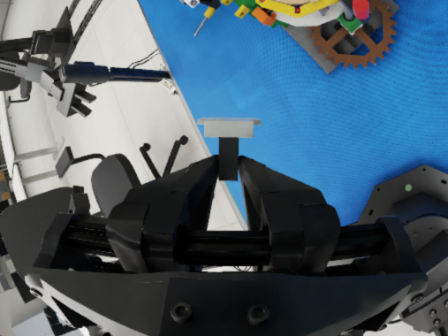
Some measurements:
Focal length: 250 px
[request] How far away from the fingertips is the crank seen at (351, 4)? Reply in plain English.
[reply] The fingertips are 8.1 inches from the crank seen at (351, 4).
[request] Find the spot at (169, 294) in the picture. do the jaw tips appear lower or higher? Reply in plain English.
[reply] The jaw tips are higher in the picture.
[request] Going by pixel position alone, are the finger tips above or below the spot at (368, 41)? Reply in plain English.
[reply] The finger tips appear below the spot at (368, 41) in the picture.
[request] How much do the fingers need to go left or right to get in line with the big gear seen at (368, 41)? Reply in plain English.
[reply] 7.7 inches to the right to line up with the big gear.
